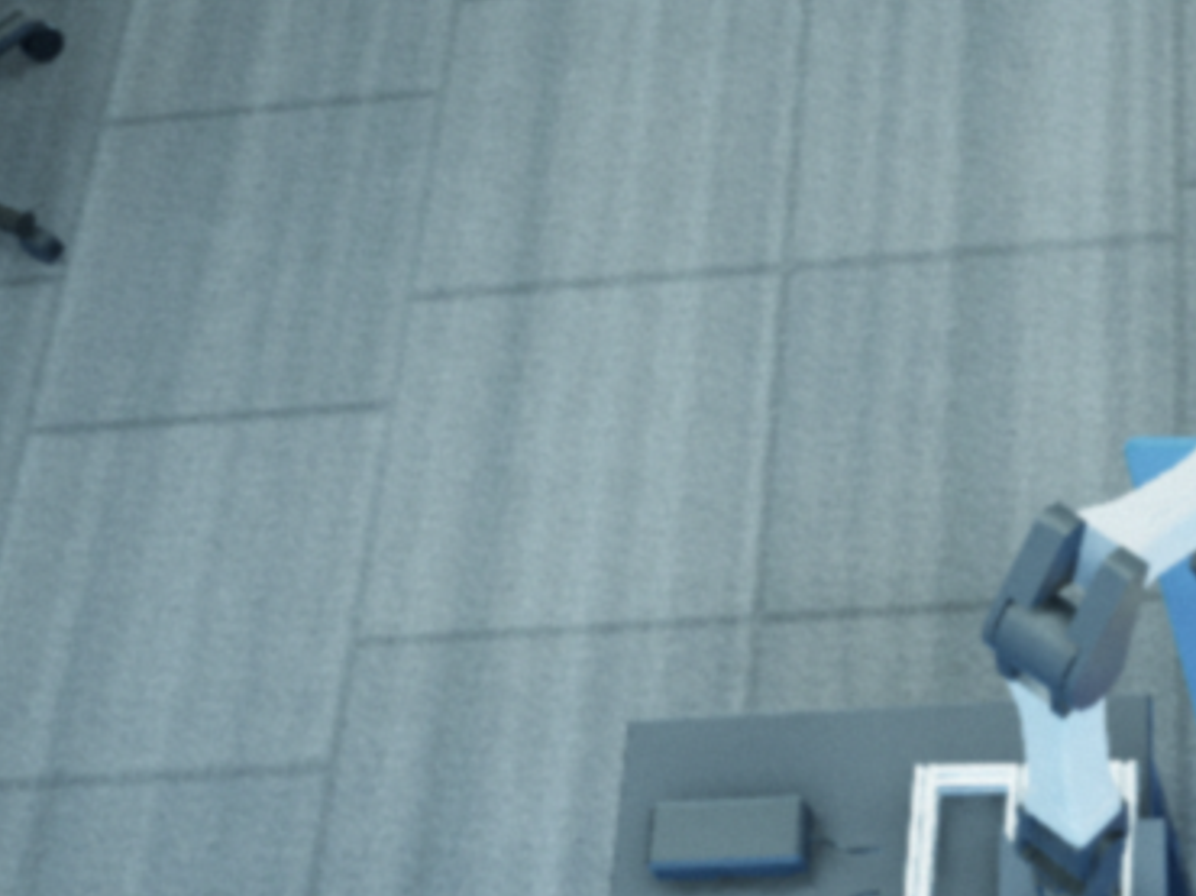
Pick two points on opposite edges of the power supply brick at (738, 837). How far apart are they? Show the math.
Real span ≈ 14.2 cm
Endpoints: (647, 842), (807, 835)
Span in the image = sqrt((807 - 647)^2 + (842 - 835)^2) = 160 px
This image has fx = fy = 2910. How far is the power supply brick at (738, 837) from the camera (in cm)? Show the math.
Distance = focal length * real span / span in the image = 2910 * 14.2 / 160 = 258.3 cm
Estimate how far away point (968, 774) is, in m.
2.526
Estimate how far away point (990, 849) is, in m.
2.502
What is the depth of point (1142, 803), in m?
2.498
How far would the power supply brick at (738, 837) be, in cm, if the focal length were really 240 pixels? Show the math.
Distance = focal length * real span / span in the image = 240 * 14.2 / 160 = 21.3 cm
